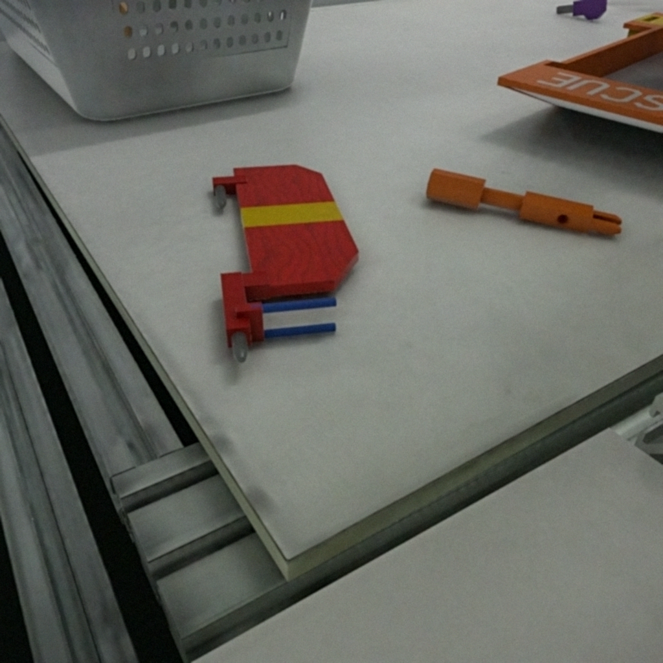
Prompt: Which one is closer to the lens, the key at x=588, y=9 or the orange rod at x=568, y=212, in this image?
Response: The orange rod

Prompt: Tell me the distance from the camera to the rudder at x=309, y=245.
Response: 32.2cm

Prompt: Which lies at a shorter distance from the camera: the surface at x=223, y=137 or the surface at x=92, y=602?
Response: The surface at x=92, y=602

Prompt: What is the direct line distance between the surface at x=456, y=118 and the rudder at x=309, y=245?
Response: 25.4cm

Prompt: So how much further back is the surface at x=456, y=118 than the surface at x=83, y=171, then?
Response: 9.6cm

